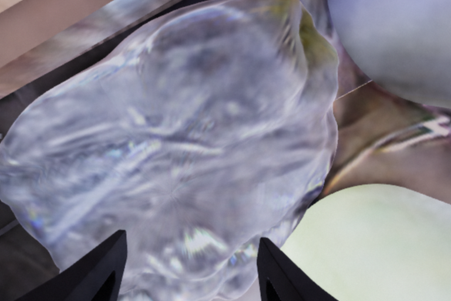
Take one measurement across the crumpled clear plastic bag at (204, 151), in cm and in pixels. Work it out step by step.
Physical span ≈ 27.0 cm
Opposite edges: (51, 258), (338, 58)
Span in the image = √((338 - 51)² + (258 - 58)²) = 350 px
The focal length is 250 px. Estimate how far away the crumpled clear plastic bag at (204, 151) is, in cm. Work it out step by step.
Distance = focal length · physical span / span in the image = 250 · 27.0 / 350 = 19.3 cm
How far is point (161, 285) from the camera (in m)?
0.199
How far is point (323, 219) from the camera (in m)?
0.255
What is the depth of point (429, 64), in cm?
18.2
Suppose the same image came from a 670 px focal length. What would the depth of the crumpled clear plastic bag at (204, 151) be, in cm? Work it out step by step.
Distance = focal length · physical span / span in the image = 670 · 27.0 / 350 = 51.7 cm
